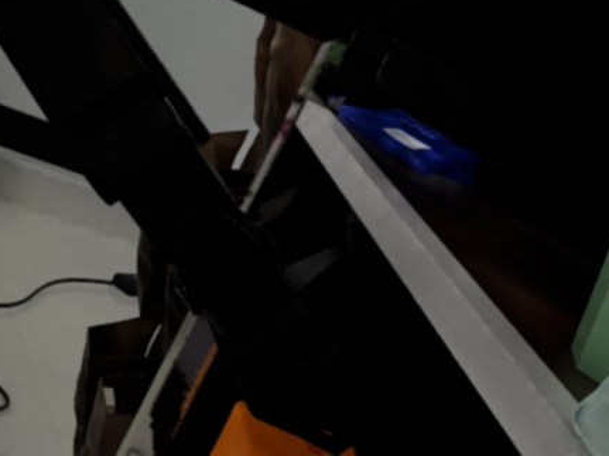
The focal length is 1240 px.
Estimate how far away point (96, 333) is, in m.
1.16
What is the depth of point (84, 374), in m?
1.10
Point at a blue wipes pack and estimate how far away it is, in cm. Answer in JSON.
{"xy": [380, 124], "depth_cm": 86.9}
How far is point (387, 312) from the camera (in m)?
0.97
